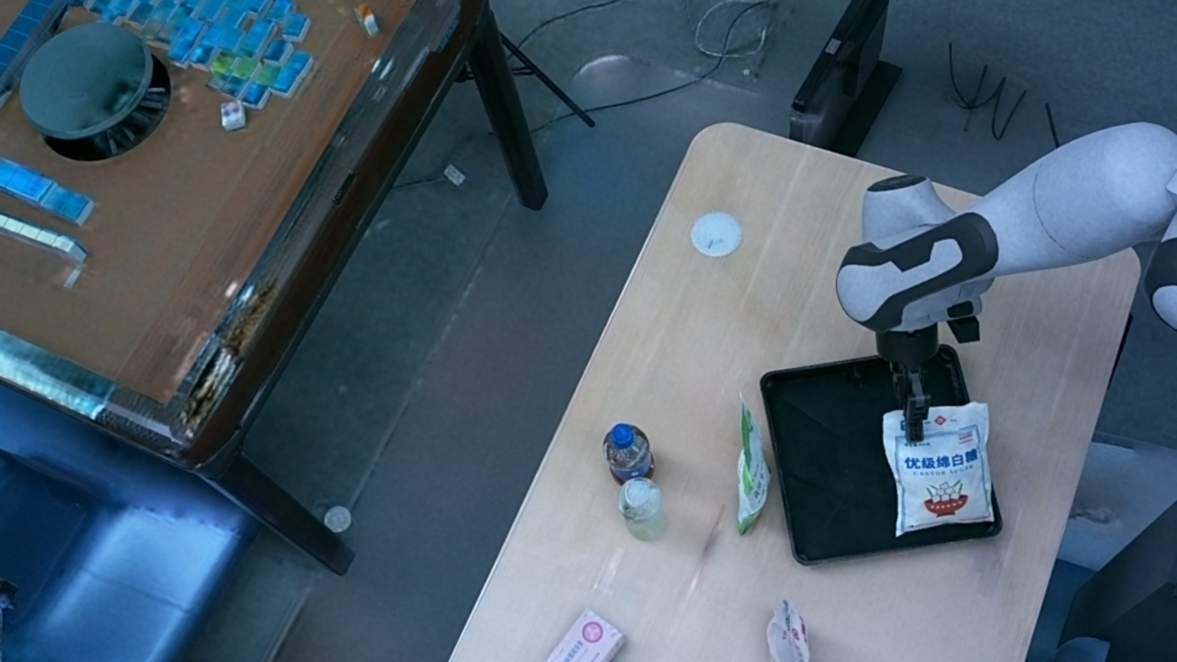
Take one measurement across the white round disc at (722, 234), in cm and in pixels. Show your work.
Physical span ~ 7.7 cm
Edge pixels: (691, 234), (742, 234)
Span in pixels = 742 - 691 = 51 px
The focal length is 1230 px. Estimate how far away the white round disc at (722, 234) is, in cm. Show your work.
Distance = focal length * physical span / span in pixels = 1230 * 7.7 / 51 = 185.7 cm
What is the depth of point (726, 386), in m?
1.78
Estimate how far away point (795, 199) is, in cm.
189.1
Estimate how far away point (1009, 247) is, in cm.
116.3
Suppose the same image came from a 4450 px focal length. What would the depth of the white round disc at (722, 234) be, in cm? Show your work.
Distance = focal length * physical span / span in pixels = 4450 * 7.7 / 51 = 671.9 cm
